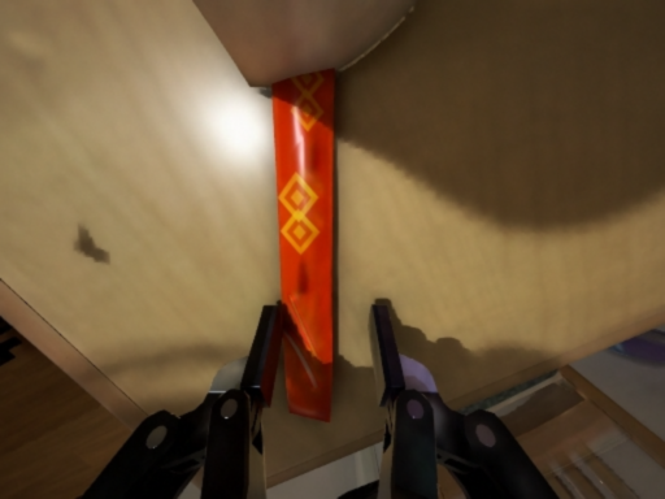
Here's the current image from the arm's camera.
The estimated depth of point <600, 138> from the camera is 99 mm.
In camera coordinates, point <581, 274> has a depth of 118 mm.
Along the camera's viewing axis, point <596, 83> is 93 mm out.
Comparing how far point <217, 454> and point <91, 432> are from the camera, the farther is point <91, 432>.
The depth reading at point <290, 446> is 146 mm.
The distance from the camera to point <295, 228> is 97 mm.
